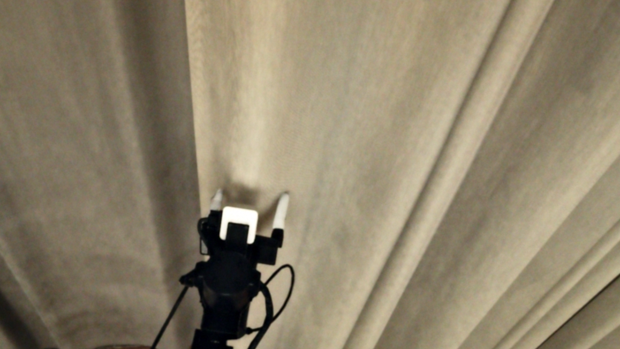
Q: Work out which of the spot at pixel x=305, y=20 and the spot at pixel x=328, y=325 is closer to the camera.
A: the spot at pixel x=305, y=20
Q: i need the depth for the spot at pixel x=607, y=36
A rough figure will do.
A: 77 cm
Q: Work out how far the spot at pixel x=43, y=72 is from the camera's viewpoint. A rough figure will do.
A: 100 cm
